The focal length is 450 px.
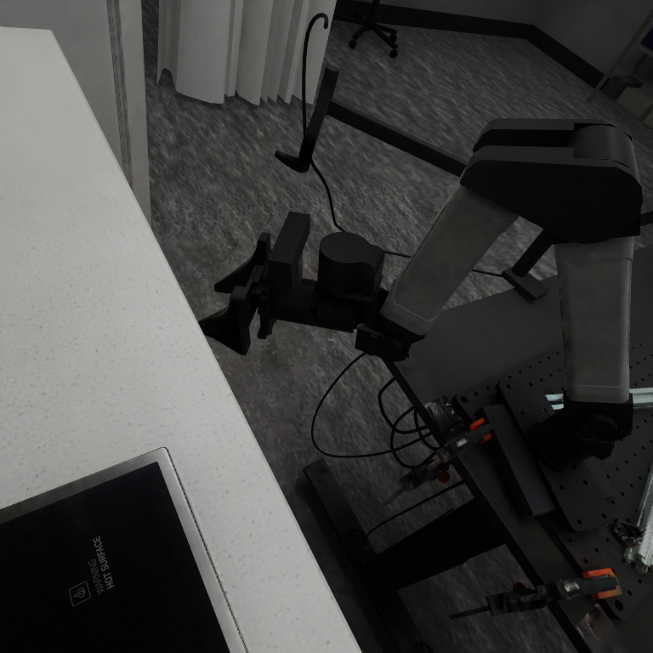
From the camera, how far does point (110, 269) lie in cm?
44.7

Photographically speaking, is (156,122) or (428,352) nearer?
(428,352)

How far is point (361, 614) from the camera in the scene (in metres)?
1.117

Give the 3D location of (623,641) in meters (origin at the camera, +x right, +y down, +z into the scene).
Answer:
(0.327, 0.346, 0.498)

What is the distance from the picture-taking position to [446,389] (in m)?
0.645

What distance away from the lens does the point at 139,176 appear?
3.378 ft

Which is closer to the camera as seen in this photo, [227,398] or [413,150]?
[227,398]

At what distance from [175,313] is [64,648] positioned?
26.4 cm

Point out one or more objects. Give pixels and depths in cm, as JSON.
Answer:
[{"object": "white panel", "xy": [133, 144], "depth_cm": 96.3}]

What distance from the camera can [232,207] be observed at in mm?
1901

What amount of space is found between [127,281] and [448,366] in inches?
17.84

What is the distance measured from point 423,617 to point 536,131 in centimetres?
119.4

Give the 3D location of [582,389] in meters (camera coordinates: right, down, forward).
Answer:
(0.261, 0.065, 0.463)

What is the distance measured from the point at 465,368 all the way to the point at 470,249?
1.012 ft

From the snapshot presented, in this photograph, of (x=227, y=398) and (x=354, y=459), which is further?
(x=354, y=459)

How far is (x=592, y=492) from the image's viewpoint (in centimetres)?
55.7

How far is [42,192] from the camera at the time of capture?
1.582ft

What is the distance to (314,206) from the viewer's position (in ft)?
6.767
